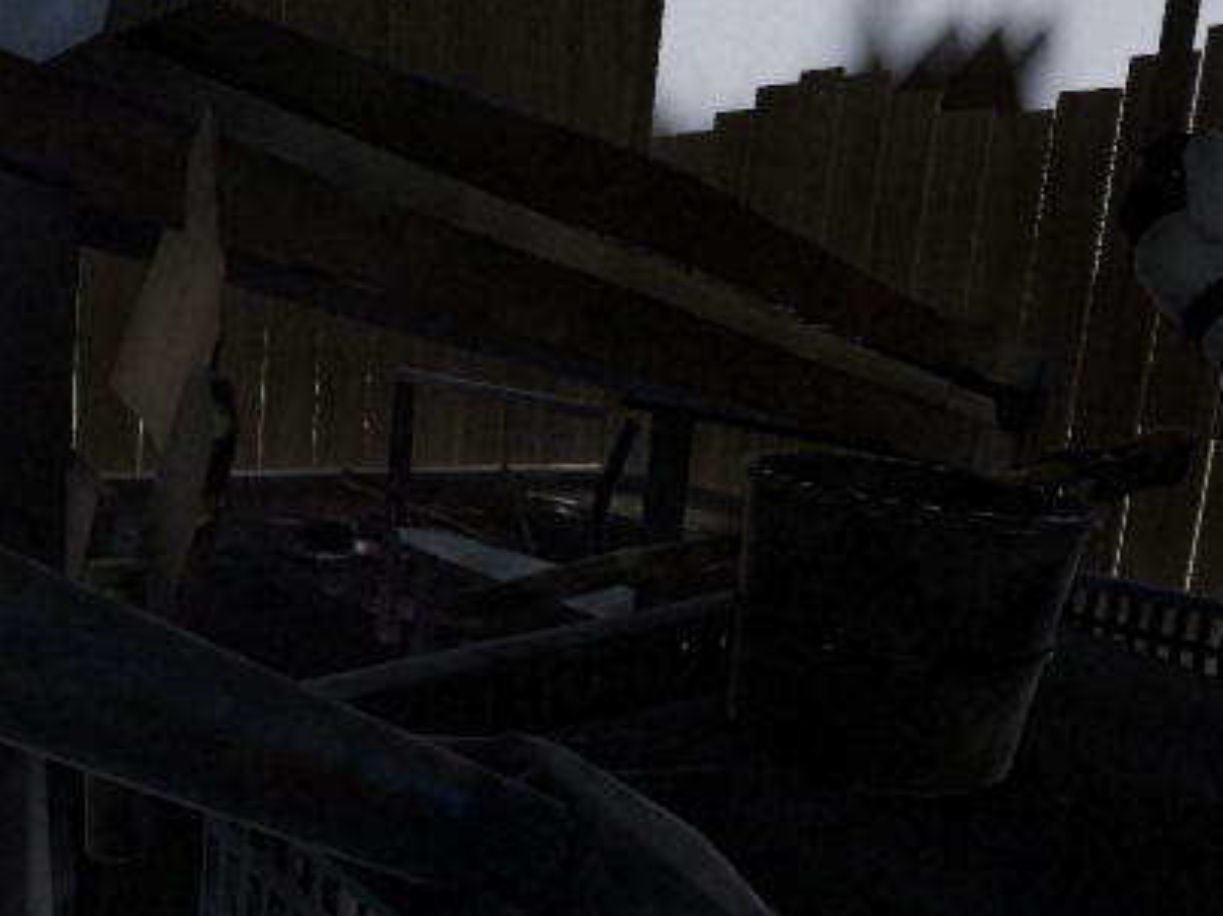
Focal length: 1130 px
What's the minimum gripper opening that fits around the metal bucket, in centimetres? 17.6 centimetres
